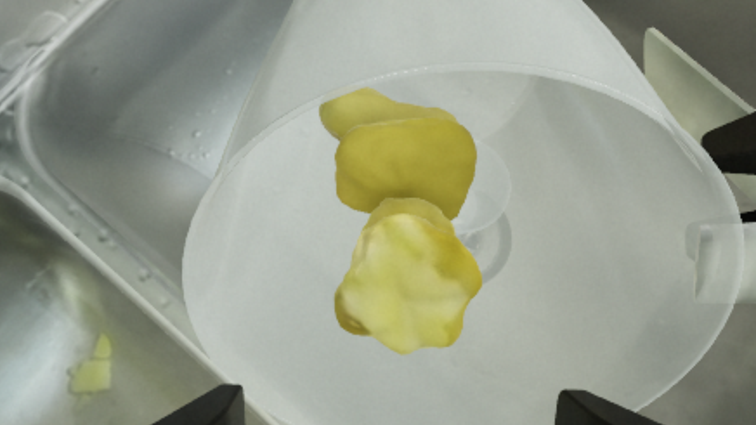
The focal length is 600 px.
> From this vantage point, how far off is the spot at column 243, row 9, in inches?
15.6 inches
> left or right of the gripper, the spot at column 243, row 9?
Left
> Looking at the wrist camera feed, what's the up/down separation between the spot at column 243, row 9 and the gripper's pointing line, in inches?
4.4 inches up
